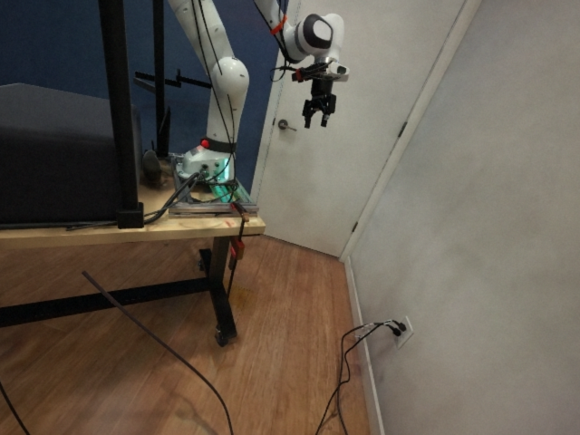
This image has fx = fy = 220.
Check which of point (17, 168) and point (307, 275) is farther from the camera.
point (307, 275)
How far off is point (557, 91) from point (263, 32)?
1327 millimeters
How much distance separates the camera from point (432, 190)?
1052 millimeters
